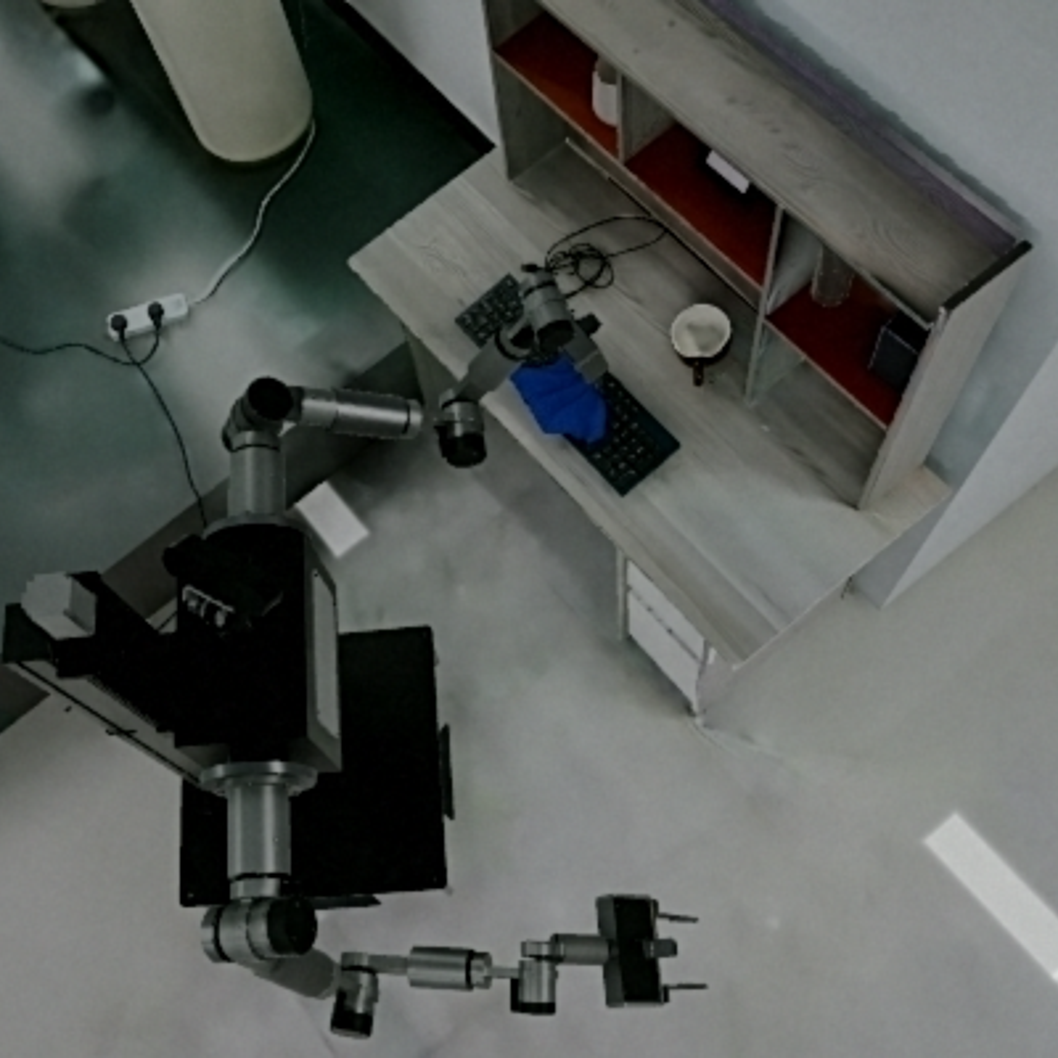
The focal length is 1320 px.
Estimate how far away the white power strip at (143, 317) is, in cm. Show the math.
Actual size ≈ 18.2 cm
Opposite edges: (108, 329), (187, 304)
Size in pixels = √((187 − 108)² + (329 − 304)²) = 83 px
Distance = focal length × actual size ÷ size in pixels = 1320 × 18.2 ÷ 83 = 289.4 cm
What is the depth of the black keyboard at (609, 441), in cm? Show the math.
Actual size ≈ 13.1 cm
Opposite edges: (589, 462), (645, 407)
Size in pixels = √((645 − 589)² + (462 − 407)²) = 78 px
Distance = focal length × actual size ÷ size in pixels = 1320 × 13.1 ÷ 78 = 221.7 cm
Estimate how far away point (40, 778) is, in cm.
290.8
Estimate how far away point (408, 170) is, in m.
3.00
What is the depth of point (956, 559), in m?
2.78
